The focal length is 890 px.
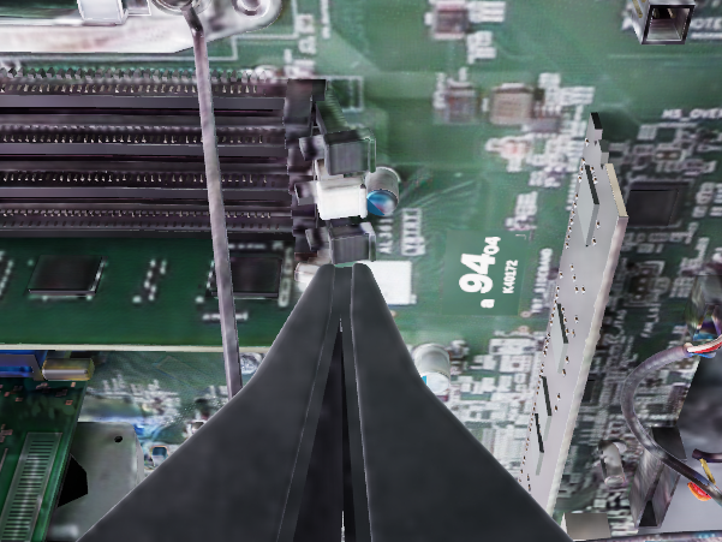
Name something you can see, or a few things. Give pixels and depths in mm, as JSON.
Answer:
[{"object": "long thin computer component", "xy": [548, 428], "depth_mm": 197}]

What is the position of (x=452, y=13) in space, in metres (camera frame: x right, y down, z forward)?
(0.015, -0.042, 0.146)

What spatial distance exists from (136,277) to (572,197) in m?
0.085

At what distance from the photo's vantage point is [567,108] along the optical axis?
0.159m

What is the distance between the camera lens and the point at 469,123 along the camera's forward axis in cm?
16.2

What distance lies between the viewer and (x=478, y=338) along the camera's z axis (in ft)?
0.669

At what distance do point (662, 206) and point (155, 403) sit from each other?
0.425 feet

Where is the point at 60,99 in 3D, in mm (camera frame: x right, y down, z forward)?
(-52, -30, 154)

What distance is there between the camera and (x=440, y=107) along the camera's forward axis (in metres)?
0.159

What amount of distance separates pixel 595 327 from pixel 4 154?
0.367 ft

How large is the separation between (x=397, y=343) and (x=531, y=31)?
0.083 m

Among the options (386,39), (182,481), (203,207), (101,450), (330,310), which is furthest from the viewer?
(101,450)

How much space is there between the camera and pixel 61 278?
6.59 inches

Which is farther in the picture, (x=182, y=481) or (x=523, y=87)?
(x=523, y=87)

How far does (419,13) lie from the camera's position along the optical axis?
0.481ft

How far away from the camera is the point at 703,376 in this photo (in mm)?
230

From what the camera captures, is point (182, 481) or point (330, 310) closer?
point (182, 481)

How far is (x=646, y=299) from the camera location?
19.4 cm
